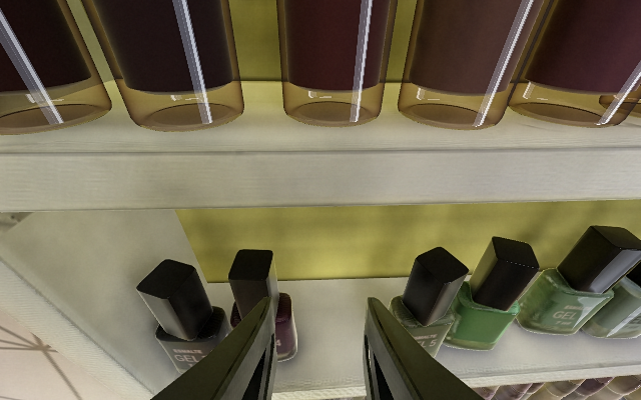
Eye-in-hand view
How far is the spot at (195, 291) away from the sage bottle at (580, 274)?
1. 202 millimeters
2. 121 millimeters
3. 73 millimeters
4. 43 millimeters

1

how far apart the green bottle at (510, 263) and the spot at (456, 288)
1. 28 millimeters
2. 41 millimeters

1

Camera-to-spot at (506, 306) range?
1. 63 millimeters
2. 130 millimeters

2

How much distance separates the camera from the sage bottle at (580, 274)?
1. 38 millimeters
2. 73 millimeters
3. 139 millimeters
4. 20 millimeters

3

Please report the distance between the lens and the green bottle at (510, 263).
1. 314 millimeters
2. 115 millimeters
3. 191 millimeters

2

